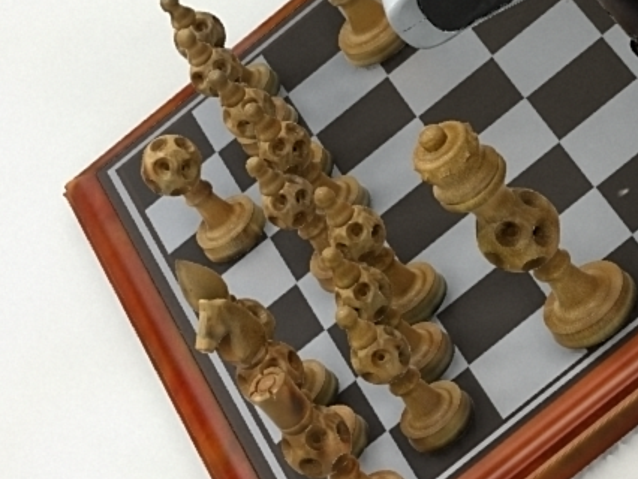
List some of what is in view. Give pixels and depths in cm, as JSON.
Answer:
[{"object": "tan pawn", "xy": [423, 415], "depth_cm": 141.6}]

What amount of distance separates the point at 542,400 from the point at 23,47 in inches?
20.09

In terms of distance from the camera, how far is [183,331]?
5.142 feet

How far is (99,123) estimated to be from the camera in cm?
175.0

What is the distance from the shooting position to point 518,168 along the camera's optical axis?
4.939 feet

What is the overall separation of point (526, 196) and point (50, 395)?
0.32 metres

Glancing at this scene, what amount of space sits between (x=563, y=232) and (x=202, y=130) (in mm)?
247

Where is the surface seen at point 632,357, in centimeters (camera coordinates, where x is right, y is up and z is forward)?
(11.3, -4.2, 139.0)

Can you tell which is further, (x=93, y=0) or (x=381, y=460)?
(x=93, y=0)

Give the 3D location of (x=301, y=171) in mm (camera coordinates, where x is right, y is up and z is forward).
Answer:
(-7, 27, 1533)

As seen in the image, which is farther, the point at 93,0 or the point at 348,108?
the point at 93,0

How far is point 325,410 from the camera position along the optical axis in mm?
1390

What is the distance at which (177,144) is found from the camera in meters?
1.56

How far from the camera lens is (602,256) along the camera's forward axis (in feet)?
4.72

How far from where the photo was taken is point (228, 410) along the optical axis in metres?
1.51

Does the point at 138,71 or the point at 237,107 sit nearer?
the point at 237,107

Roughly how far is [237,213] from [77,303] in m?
0.12

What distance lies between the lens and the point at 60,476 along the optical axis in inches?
62.40
